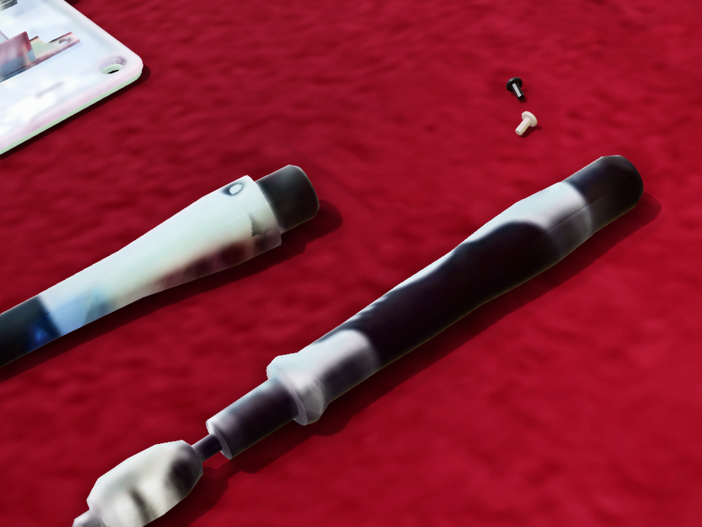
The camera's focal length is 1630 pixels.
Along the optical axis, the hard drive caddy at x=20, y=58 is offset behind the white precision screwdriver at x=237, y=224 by 0.074 meters.
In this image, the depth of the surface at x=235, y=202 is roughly 0.368 meters.
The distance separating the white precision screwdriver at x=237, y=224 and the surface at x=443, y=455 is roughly 0.077 meters.
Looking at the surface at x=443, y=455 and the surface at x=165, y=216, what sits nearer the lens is the surface at x=443, y=455.
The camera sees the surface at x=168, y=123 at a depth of 0.422 meters.
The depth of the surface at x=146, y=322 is 0.368 meters.
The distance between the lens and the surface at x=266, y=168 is 0.402 meters.
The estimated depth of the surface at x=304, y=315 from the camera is 0.362 meters.
